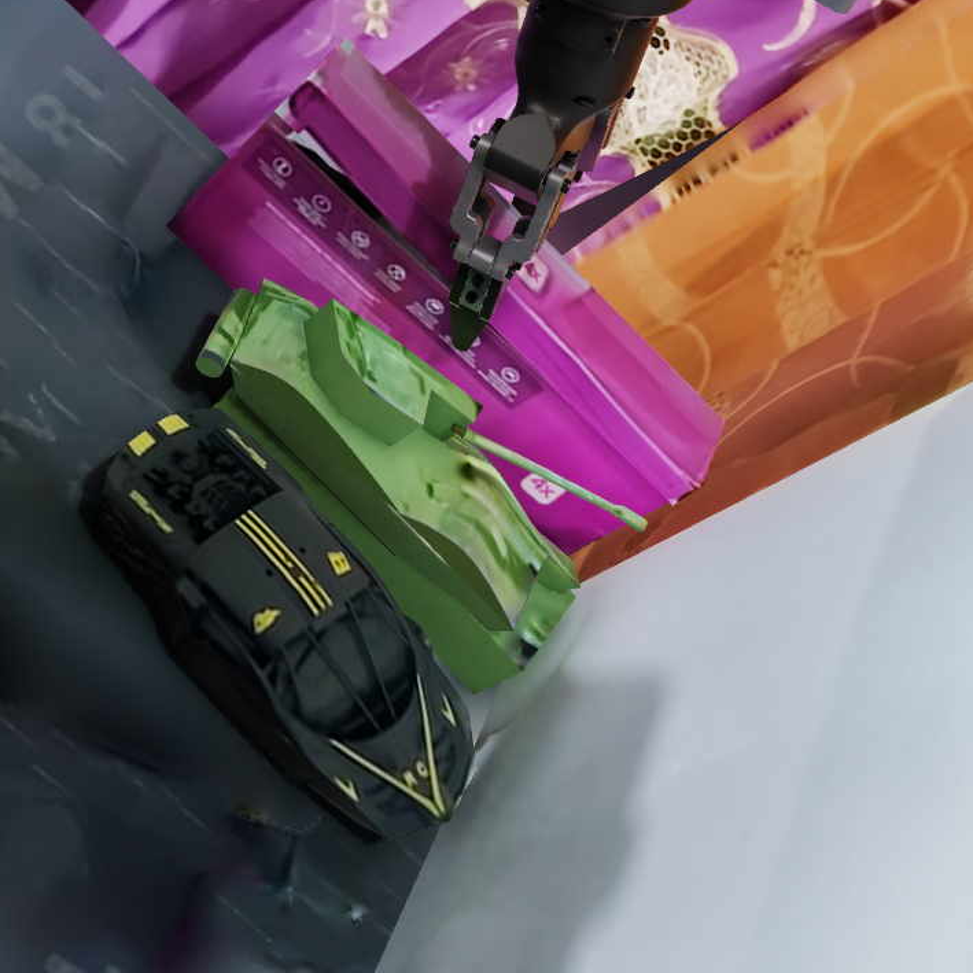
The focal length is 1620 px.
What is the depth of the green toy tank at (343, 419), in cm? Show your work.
Actual span ~ 21.2 cm
Edge pixels: (221, 314), (565, 611)
Apparent span = sqrt((565 - 221)**2 + (611 - 314)**2) = 454 px
Distance = focal length * actual span / apparent span = 1620 * 21.2 / 454 = 75.6 cm
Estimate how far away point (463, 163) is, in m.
0.72
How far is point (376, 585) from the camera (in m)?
0.68
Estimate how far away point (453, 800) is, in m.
0.70
